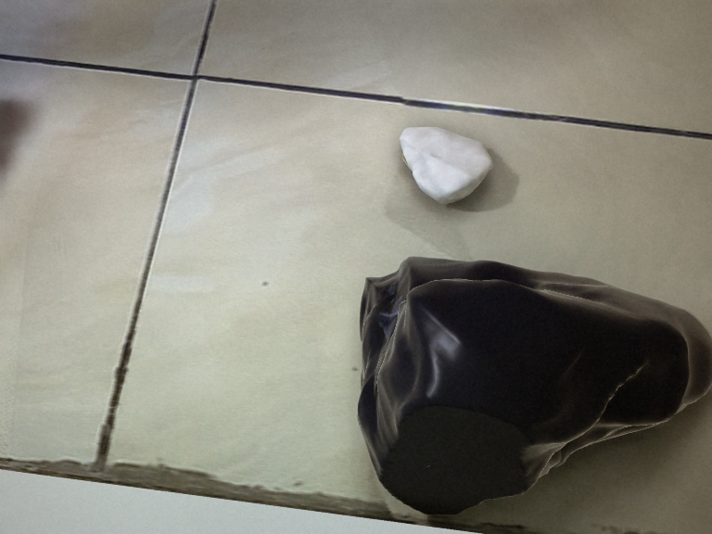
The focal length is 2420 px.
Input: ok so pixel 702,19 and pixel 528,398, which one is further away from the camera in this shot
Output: pixel 702,19
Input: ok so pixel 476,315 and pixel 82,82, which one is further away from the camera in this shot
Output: pixel 82,82
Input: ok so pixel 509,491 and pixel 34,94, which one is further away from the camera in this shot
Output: pixel 34,94
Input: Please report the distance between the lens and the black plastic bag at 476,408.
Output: 1.39 metres
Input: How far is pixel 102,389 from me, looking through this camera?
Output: 1.59 metres
